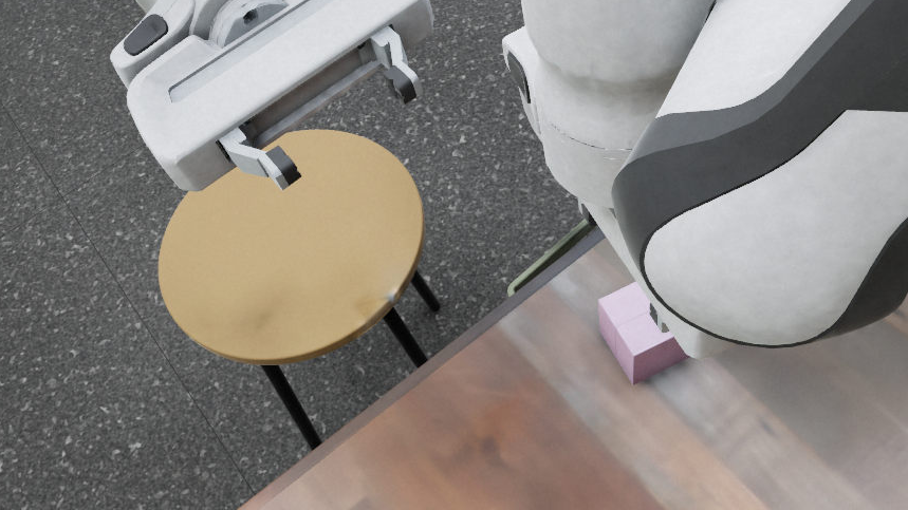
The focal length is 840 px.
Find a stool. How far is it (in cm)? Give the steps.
Position in the image: (259, 282)
Endpoints: (211, 351), (418, 190)
Size in pixels = √((418 - 211)² + (351 - 190)²) = 262 px
Physical size ≈ 30.5 cm
Distance = focal length · physical size / size in pixels = 840 · 30.5 / 262 = 97.8 cm
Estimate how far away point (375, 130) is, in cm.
167.0
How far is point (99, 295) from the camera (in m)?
1.57
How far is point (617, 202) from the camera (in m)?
0.29
